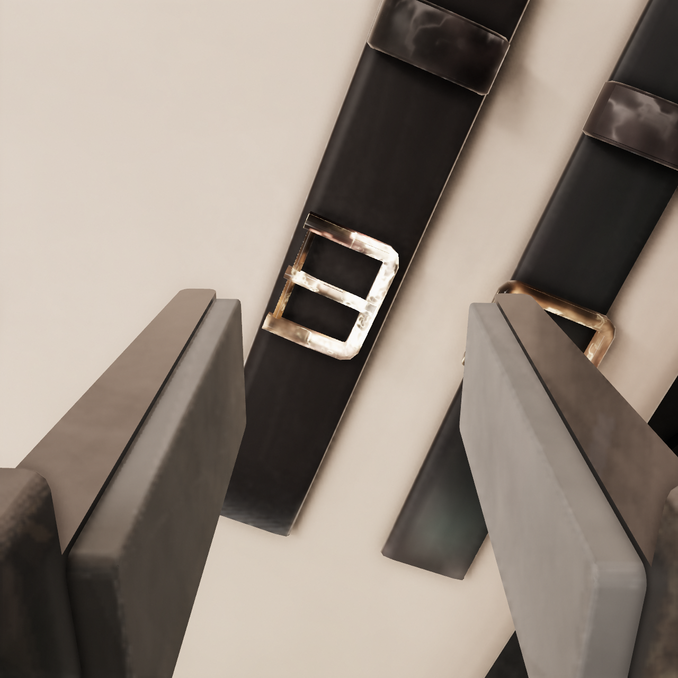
<question>Who's farther from the camera here, the spot at (443, 524) or the buckle at (371, 305)?</question>
<answer>the spot at (443, 524)</answer>
<question>Who's farther from the camera here, the spot at (515, 618) or the spot at (355, 290)?</question>
<answer>the spot at (355, 290)</answer>
<question>Who's farther from the camera here, the spot at (313, 315) or the spot at (158, 372)?</question>
<answer>the spot at (313, 315)</answer>
<question>What's the camera depth reading for the spot at (536, 368)? Round it.</question>
<answer>7 cm</answer>
<question>From the viewpoint of this shot, is the spot at (476, 385) under 20 cm away? Reply YES or NO.</question>
<answer>YES</answer>
